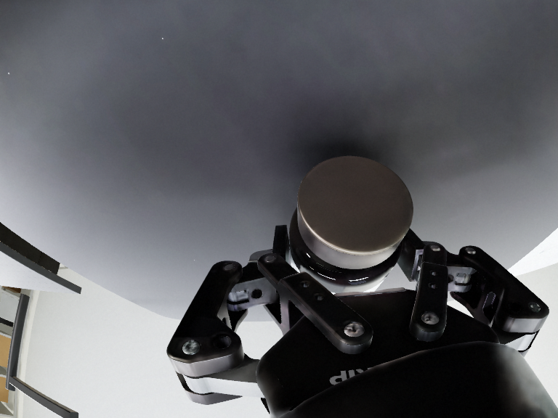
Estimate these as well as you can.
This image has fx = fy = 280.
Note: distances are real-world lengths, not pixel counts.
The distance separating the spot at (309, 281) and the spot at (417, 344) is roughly 45 mm.
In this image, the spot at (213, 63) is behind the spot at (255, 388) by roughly 32 mm.
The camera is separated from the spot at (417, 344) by 74 mm.
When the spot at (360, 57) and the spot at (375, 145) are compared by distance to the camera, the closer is the spot at (360, 57).
